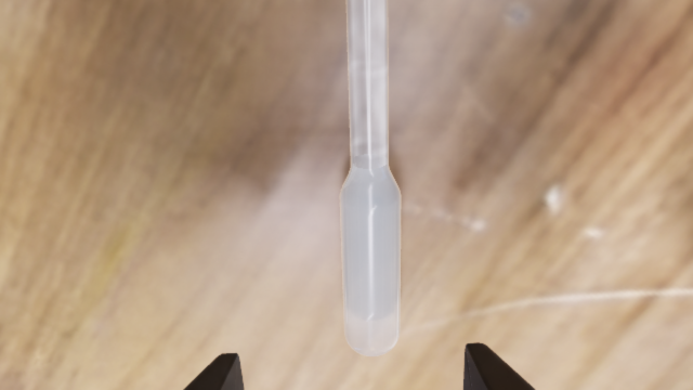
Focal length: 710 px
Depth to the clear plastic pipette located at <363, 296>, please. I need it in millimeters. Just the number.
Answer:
142
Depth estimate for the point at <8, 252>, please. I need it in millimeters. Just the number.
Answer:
151
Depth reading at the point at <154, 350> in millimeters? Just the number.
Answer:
164
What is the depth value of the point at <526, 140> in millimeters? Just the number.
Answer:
140
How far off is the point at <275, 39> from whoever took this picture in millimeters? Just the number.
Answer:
130
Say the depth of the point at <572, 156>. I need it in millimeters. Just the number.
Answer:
141
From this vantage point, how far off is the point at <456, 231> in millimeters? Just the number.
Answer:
149
